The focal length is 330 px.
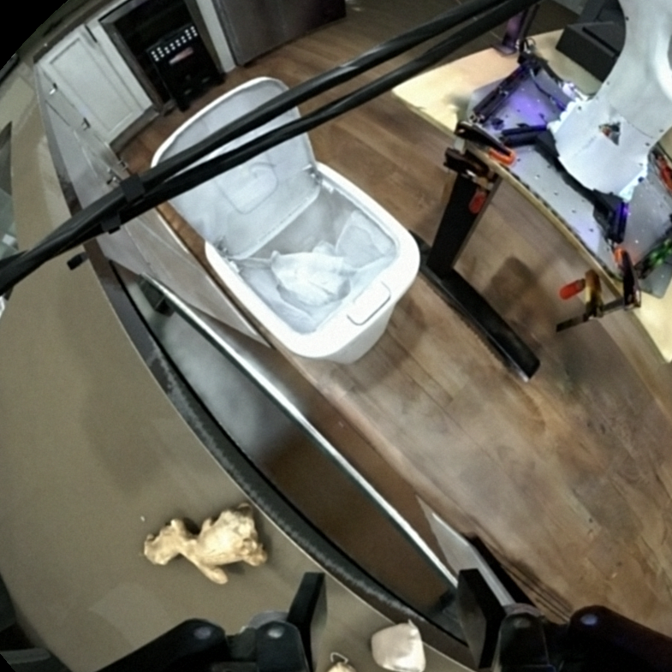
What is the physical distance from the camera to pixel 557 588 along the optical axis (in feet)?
2.724

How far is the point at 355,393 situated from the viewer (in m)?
1.094

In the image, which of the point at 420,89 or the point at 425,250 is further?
the point at 425,250

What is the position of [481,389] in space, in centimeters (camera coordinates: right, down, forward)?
(50.6, 18.2, 104.8)

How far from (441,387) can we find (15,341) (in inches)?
43.62

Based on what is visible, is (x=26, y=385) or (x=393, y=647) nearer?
(x=393, y=647)

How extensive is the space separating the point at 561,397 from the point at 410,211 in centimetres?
93.5

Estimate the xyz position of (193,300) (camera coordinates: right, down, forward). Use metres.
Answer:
(-0.267, -0.068, 0.574)

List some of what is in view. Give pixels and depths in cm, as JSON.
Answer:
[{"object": "tan ginger root", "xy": [220, 544], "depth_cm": 16.2}]

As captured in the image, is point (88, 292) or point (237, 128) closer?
point (237, 128)

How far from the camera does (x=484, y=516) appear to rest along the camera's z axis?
953 millimetres

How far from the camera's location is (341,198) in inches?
26.67

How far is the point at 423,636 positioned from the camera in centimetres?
16.1

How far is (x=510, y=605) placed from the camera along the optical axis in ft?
0.214

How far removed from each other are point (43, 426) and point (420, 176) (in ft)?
4.655

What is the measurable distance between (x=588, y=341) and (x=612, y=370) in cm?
17.4

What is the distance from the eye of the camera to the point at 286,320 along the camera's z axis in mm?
615

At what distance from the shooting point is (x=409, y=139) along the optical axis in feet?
4.239
